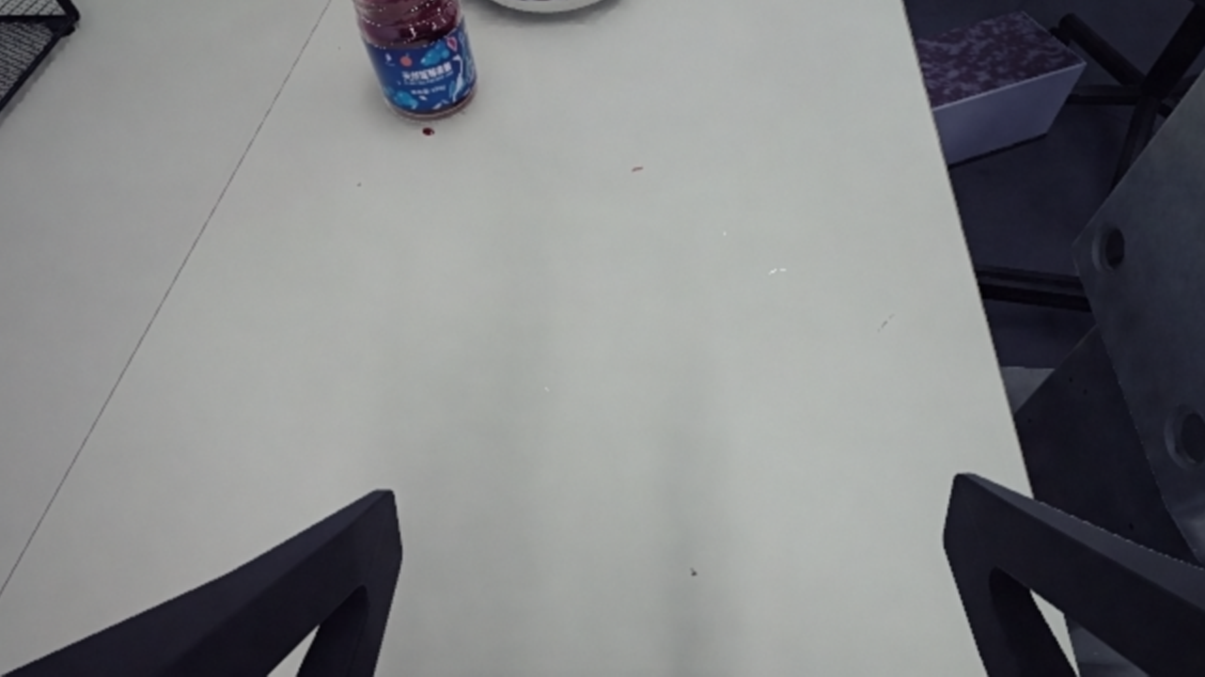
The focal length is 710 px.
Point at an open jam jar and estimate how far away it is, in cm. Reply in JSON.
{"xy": [435, 68], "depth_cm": 40.0}
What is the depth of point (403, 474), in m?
0.301
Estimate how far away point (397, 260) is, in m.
0.370
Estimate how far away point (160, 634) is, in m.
0.067
